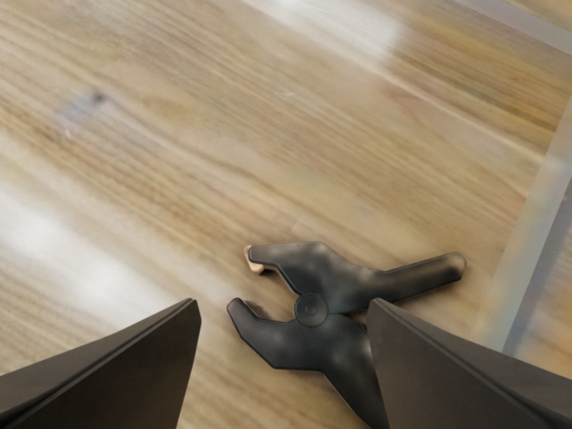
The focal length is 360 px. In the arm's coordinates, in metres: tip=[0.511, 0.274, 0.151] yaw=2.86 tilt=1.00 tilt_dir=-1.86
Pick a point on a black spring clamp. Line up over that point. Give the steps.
Black spring clamp: pixel (324, 330)
Going straight down, the gripper lands at: (282, 315)
Gap right in the picture ≈ 0.020 m
Gap up in the picture ≈ -0.007 m
Picture right, in the arm's axes = (cos(yaw), sin(yaw)) = (cos(2.86), sin(2.86)) = (-0.961, 0.278)
Picture up, in the arm's axes = (-sin(yaw), cos(yaw)) = (-0.278, -0.961)
Move = gap right * picture right + gap up * picture up = 0.020 * (-0.961, 0.278) + (-0.007) * (-0.278, -0.961) = (-0.017, 0.012) m
New position = tip + move = (0.511, 0.274) + (-0.017, 0.012) = (0.494, 0.286) m
Distance to move = sqrt((-0.017)^2 + 0.012^2) = 0.021 m
Lined up to begin with (within 0.02 m)? 0.021 >= 0.02, so no
